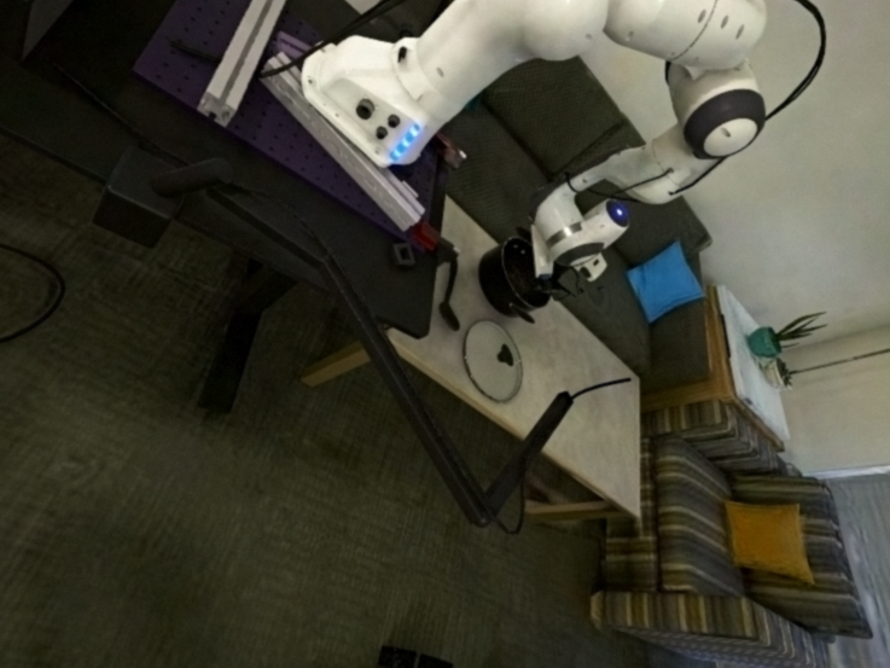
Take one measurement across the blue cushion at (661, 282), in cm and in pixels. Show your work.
Physical size ≈ 24.5 cm
Opposite edges: (637, 295), (689, 269)
Apparent size = sqrt((689 - 637)^2 + (295 - 269)^2) = 58 px
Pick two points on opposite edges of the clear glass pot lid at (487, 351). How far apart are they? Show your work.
Physical size ≈ 23.1 cm
Opposite edges: (473, 323), (511, 398)
Apparent size = sqrt((511 - 473)^2 + (398 - 323)^2) = 84 px
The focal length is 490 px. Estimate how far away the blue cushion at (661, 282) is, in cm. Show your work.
Distance from the camera = focal length * physical size / apparent size = 490 * 24.5 / 58 = 207.0 cm
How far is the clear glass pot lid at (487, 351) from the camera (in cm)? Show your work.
Distance from the camera = focal length * physical size / apparent size = 490 * 23.1 / 84 = 134.8 cm
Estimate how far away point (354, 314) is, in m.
0.563
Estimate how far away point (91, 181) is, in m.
1.242
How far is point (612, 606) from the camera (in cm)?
191.6
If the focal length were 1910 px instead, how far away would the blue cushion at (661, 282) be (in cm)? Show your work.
Distance from the camera = focal length * physical size / apparent size = 1910 * 24.5 / 58 = 806.8 cm
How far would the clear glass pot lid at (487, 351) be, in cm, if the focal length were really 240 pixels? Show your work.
Distance from the camera = focal length * physical size / apparent size = 240 * 23.1 / 84 = 66.0 cm
